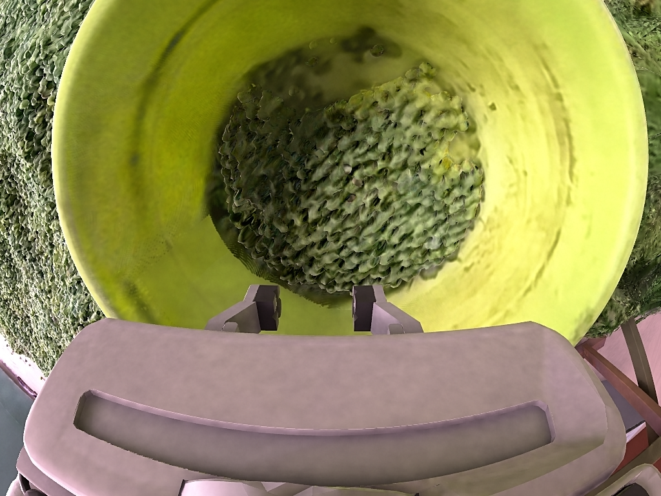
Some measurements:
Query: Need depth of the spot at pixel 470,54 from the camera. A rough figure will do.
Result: 21 centimetres.
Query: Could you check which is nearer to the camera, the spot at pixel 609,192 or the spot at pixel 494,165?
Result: The spot at pixel 609,192.
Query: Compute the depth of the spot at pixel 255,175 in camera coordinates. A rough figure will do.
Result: 29 centimetres.
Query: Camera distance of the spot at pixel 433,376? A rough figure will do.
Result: 8 centimetres.
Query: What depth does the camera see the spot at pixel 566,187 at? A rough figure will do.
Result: 20 centimetres.
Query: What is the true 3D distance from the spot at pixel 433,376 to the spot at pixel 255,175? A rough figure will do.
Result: 27 centimetres.
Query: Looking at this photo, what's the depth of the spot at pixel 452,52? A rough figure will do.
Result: 22 centimetres.
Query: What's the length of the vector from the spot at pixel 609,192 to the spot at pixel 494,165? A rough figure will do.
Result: 15 centimetres.
